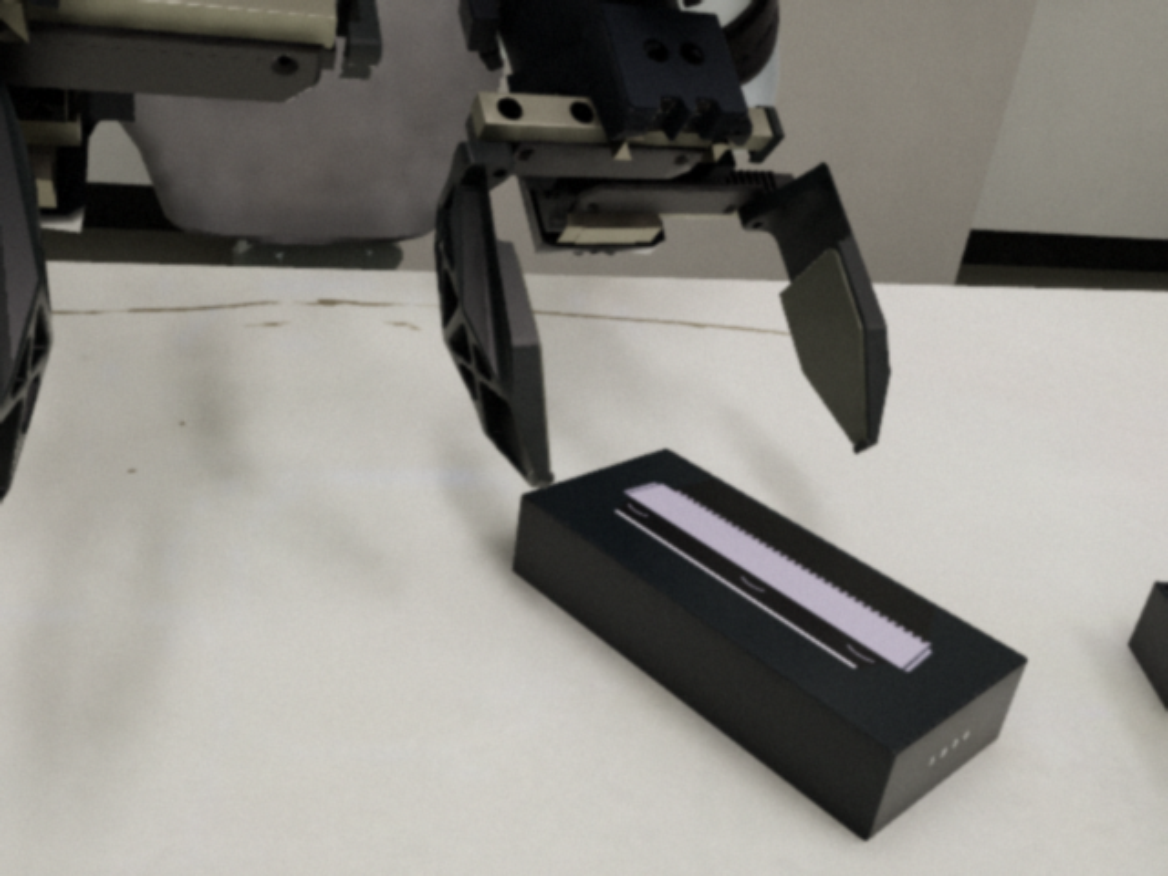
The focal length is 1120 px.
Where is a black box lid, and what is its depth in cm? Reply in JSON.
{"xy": [867, 690], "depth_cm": 22.6}
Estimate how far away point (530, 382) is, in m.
0.241
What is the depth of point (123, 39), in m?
0.165
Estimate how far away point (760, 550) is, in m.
0.270
